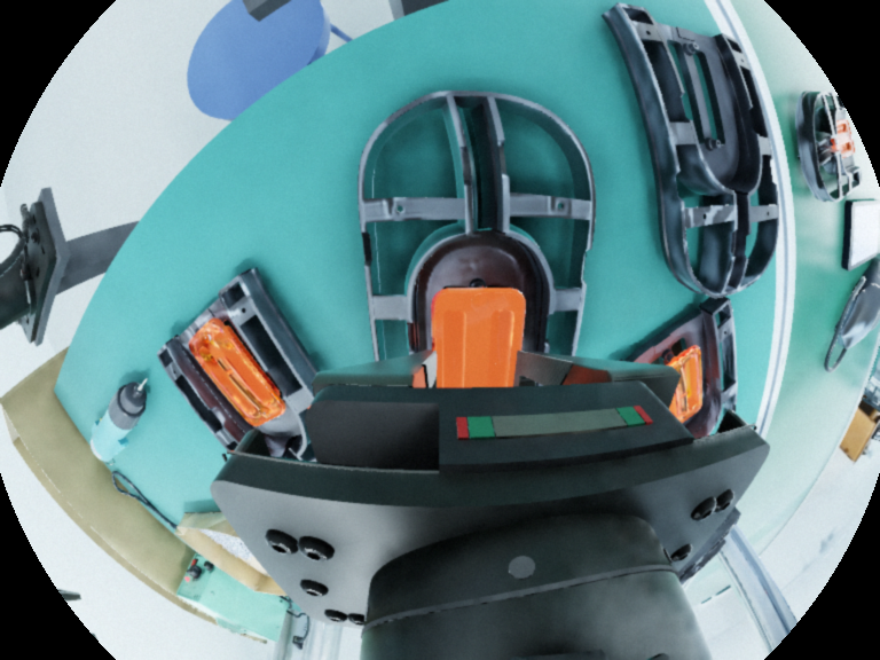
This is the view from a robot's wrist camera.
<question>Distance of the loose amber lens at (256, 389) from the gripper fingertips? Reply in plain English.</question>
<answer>Straight-line range from the fingertips to the loose amber lens at (256, 389): 13 centimeters.</answer>
